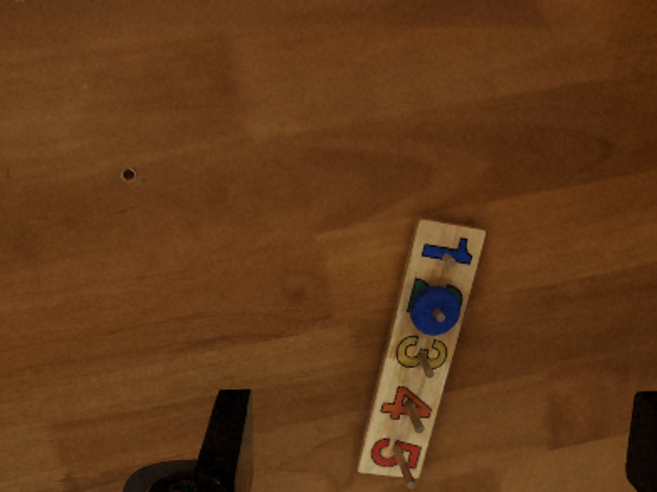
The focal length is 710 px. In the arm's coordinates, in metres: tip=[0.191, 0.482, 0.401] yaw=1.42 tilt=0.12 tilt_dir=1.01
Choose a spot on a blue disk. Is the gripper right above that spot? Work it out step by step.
Blue disk: at (422, 311)
Spot straight below the gripper: (288, 169)
Offset right in the image ≈ 0.100 m
Offset up in the image ≈ -0.105 m
Image right, in the arm's axes = (cos(yaw), sin(yaw)) = (cos(1.42), sin(1.42)) = (0.150, 0.989)
Image up, in the arm's axes = (-sin(yaw), cos(yaw)) = (-0.989, 0.150)
Move = offset right × image right + offset up × image up = 0.100 × (0.150, 0.989) + (-0.105) × (-0.989, 0.150) = (0.119, 0.083) m
Target = tip + move = (0.191, 0.482) + (0.119, 0.083) = (0.310, 0.565) m
Distance to move = √(0.119² + 0.083²) = 0.145 m
Lined up (within 0.02 m)? 0.145 ≥ 0.02, so no
